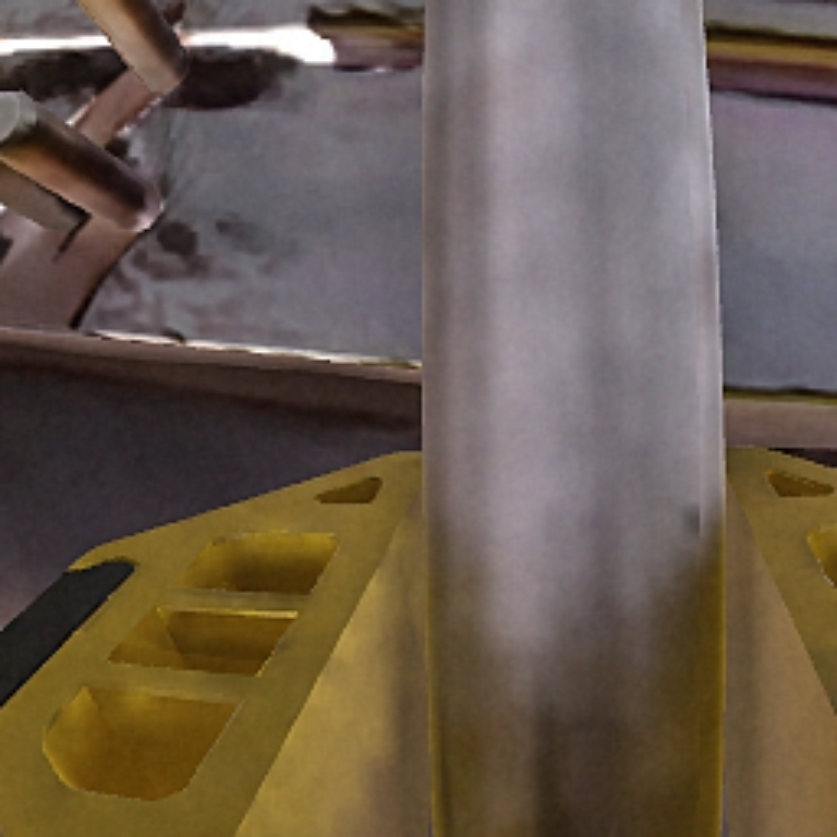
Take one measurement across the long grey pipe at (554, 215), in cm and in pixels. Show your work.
Real size ≈ 2.5 cm
Endpoints: (422, 215), (716, 215)
Apparent size = 716 − 422 = 294 px
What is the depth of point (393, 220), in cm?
13.6
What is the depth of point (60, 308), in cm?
13.4
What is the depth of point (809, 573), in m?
0.065
